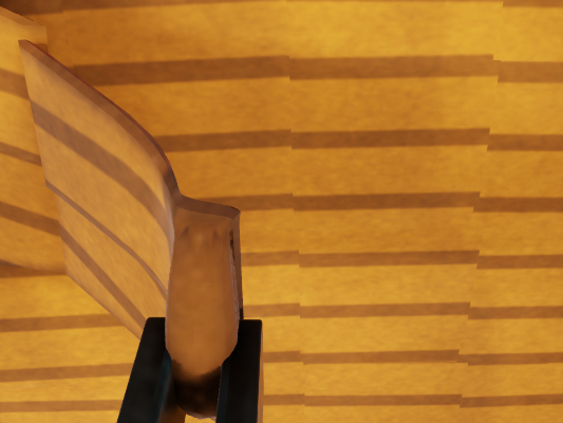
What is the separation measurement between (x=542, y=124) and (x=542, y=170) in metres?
0.02

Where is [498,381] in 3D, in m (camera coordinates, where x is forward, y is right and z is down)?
(0.326, 0.095, 0.075)

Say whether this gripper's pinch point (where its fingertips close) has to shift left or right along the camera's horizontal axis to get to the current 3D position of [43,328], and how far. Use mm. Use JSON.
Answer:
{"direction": "left", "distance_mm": 81}

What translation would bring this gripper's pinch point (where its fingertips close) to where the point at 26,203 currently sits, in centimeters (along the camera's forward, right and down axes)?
(9.3, -6.8, -3.2)

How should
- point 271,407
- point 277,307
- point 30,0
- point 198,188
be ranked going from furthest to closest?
point 271,407 → point 277,307 → point 198,188 → point 30,0

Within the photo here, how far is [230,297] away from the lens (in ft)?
0.44

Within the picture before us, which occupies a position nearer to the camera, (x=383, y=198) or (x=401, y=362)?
(x=383, y=198)

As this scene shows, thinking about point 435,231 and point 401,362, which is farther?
point 401,362

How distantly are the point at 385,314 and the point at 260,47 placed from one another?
0.408ft

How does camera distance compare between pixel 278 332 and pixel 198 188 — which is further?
pixel 278 332

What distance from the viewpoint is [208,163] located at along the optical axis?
0.867 feet

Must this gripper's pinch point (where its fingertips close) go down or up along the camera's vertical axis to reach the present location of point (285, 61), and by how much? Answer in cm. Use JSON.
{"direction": "up", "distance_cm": 7.9}

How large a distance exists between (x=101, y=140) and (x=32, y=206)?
72mm

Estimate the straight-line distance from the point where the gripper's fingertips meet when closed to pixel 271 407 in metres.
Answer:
0.19

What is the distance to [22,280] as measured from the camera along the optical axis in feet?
0.95

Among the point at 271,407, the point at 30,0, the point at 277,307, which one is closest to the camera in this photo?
the point at 30,0

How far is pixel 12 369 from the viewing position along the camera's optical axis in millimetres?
311

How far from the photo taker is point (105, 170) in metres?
0.19

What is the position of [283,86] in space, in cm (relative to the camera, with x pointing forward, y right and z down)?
(24.9, 0.1, -4.2)

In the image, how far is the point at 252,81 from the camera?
248mm

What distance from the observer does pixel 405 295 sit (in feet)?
0.98

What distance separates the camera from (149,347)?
0.14 m

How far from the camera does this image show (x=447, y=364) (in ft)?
1.05

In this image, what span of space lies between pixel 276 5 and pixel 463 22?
6.0 cm

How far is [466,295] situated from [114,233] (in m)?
0.16

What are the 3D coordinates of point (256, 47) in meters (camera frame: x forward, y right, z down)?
(0.242, -0.008, -0.053)

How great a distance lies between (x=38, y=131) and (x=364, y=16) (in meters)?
0.11
